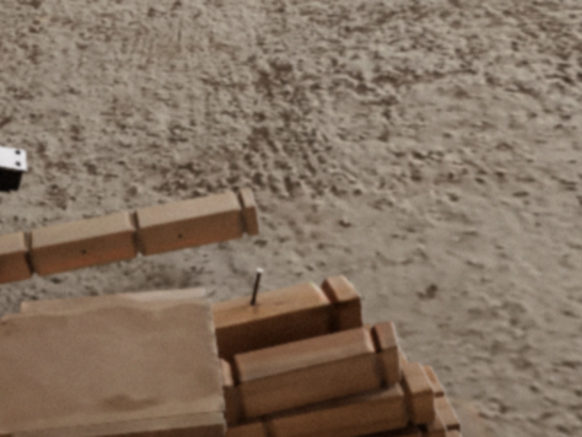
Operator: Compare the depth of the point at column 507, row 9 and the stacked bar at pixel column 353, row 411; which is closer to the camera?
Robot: stacked bar at pixel column 353, row 411
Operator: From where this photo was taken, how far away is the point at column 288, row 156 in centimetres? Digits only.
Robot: 100
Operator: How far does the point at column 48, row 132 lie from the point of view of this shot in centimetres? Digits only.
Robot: 108
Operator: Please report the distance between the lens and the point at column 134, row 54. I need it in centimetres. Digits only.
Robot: 120
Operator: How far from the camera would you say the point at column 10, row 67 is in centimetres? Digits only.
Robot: 121
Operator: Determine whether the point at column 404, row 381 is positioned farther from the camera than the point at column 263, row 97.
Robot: no
